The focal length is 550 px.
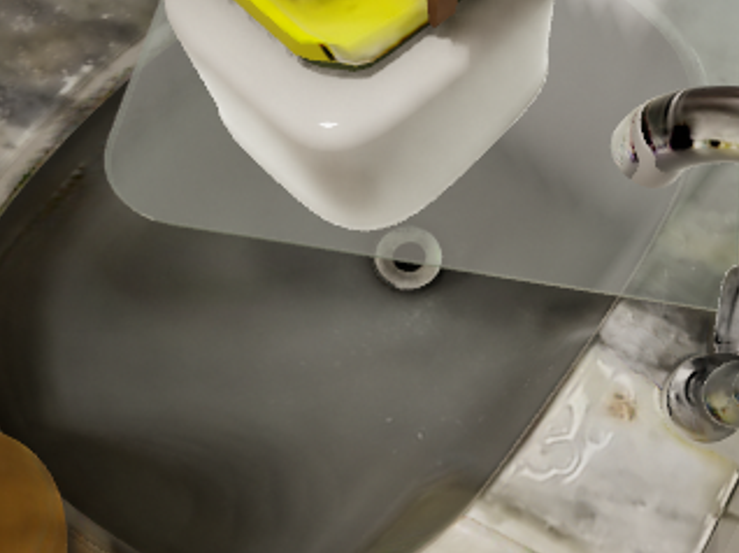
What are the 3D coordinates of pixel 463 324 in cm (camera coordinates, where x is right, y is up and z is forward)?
(8.5, -4.3, 46.6)

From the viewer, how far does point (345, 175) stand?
28.2 centimetres

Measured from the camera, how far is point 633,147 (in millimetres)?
159

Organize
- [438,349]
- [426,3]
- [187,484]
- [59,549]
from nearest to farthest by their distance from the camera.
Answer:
[426,3], [59,549], [187,484], [438,349]

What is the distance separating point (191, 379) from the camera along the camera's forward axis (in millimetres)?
461

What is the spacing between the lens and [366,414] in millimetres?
452

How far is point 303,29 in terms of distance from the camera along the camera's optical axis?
246mm

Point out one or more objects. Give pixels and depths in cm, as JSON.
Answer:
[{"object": "white plastic tub", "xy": [393, 140], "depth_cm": 27.2}]

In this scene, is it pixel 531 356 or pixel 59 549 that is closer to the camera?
pixel 59 549

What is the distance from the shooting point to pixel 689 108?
0.135 m

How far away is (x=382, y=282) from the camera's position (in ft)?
1.627

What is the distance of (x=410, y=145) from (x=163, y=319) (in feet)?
0.862

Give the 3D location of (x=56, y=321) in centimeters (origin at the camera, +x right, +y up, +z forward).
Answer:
(-16.5, -3.1, 42.5)

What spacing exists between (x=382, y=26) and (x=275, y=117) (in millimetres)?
59

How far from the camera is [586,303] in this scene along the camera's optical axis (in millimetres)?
396

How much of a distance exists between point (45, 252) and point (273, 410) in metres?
0.163

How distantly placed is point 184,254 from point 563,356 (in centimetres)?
28.9
